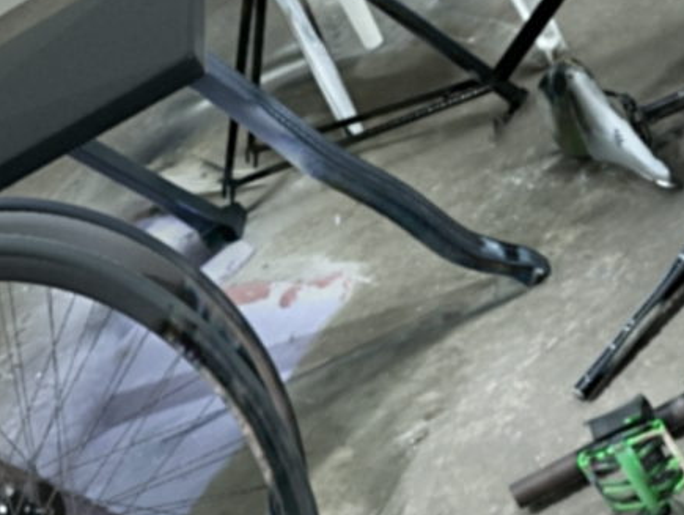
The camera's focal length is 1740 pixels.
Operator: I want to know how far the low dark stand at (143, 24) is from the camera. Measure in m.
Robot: 2.22 m
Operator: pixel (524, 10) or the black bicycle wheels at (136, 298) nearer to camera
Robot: the black bicycle wheels at (136, 298)
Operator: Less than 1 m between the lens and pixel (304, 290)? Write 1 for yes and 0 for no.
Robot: 0
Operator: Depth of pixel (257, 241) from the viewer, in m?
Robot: 2.76 m
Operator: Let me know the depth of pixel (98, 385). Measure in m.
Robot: 2.65 m
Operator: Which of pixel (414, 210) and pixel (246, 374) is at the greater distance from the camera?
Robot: pixel (414, 210)
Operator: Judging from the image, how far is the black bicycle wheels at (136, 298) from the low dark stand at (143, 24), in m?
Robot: 0.52 m
